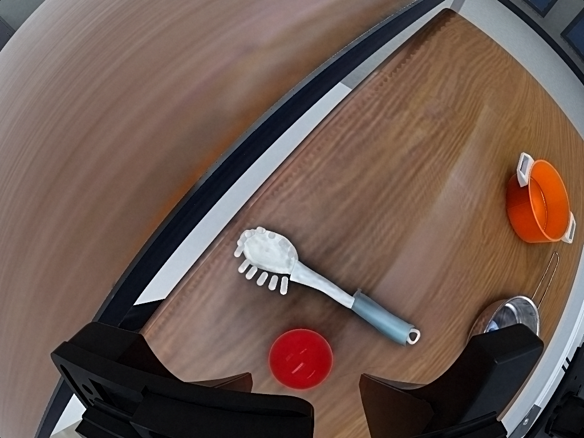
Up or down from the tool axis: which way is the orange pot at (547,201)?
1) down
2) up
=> 2
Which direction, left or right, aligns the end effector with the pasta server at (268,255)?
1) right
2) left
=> 2
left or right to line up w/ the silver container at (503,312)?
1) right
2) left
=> 1
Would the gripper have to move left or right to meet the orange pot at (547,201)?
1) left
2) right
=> 2
